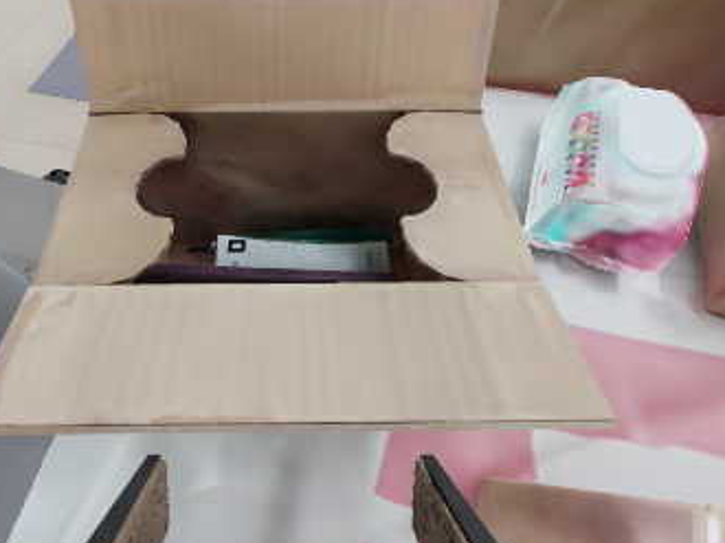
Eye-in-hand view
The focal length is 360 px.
how far past the spot at pixel (x=482, y=315) is the spot at pixel (x=688, y=339), depth-wise
(Unit: inches)
Answer:
About 7.7 in.
how far past the brown carton at (x=194, y=117) is the wet wipes pack at (x=587, y=207), depth-wise
(Unit: inches)
Answer:
About 5.1 in.
how far past the spot at pixel (x=203, y=97) is the spot at pixel (x=723, y=229), depth-wise
(Unit: inches)
Answer:
About 7.9 in.
how far past the spot at pixel (x=603, y=225) is the spot at pixel (x=499, y=154), depth-wise
(Unit: inches)
Answer:
About 3.5 in.
